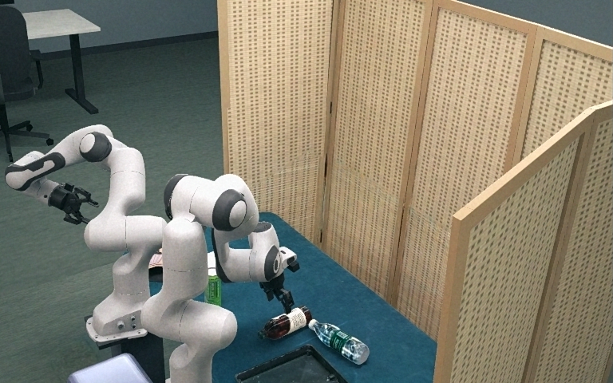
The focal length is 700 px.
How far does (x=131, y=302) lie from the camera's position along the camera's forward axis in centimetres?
223.9

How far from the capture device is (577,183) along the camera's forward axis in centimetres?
150.1

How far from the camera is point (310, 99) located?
2.962 metres

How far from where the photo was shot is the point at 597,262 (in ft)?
5.706

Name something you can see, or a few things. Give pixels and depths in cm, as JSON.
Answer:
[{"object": "dark brown bottle", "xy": [272, 326], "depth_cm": 225.5}, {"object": "clear plastic bottle", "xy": [339, 339], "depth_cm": 221.1}]

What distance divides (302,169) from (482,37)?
1.079 meters

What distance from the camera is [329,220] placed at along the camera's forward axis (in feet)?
10.713

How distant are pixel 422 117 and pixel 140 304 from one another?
1.212 meters

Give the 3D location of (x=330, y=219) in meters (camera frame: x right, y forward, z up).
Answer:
(0.113, 3.253, -0.128)

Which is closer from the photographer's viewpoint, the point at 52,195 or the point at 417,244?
the point at 52,195

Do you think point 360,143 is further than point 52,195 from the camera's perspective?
Yes

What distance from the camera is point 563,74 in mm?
2044

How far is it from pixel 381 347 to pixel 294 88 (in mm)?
1156

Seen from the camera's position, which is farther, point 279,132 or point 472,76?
point 279,132

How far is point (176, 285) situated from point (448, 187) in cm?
124.2

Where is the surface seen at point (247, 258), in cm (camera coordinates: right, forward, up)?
(-16.8, 201.3, -19.3)

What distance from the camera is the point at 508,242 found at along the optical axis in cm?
124.2

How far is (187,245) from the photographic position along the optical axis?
164.6 cm
